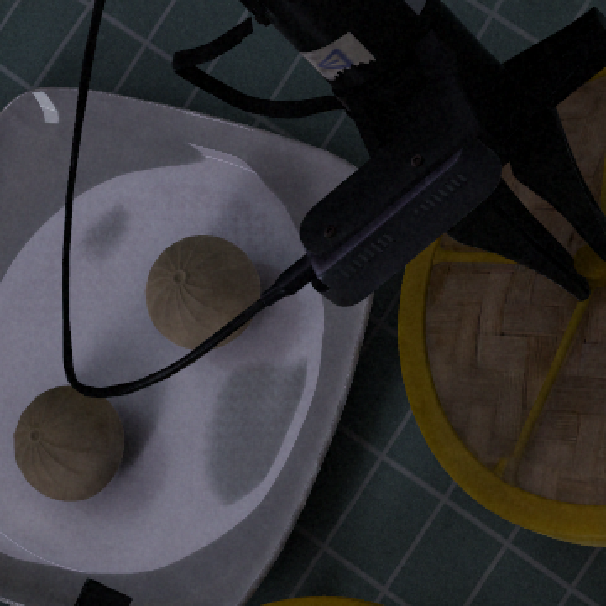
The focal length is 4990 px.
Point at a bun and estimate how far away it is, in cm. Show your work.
Location: (79, 449)
Edges: (16, 425), (118, 463)
Apparent span = √((118 - 16)² + (463 - 425)²) = 109 px
True span ≈ 5.0 cm
Distance from the camera = focal length × true span / apparent span = 4990 × 5.0 / 109 = 228.9 cm
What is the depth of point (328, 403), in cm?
220.3
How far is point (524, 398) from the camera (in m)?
2.089
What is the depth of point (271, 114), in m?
2.034
